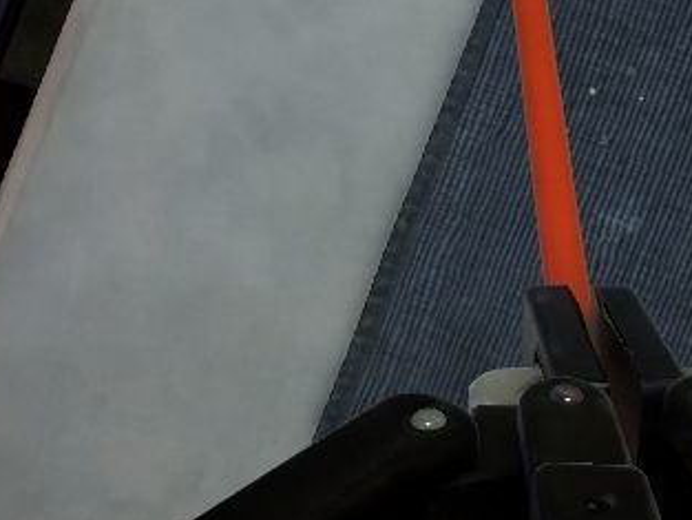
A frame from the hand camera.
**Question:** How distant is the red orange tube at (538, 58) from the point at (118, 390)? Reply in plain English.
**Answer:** The point at (118, 390) and the red orange tube at (538, 58) are 25.7 centimetres apart.

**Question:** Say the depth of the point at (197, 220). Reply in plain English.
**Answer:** The distance from the camera to the point at (197, 220) is 39.8 centimetres.

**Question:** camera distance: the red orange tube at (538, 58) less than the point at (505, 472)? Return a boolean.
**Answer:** false

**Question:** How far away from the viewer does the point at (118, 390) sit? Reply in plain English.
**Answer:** The camera is separated from the point at (118, 390) by 40.4 centimetres.

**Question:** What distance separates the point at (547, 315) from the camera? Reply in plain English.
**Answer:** Seen from the camera, the point at (547, 315) lies at a depth of 15.2 centimetres.

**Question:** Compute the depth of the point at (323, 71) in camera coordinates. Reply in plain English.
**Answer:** From the look of it, the point at (323, 71) is 39.1 centimetres from the camera.

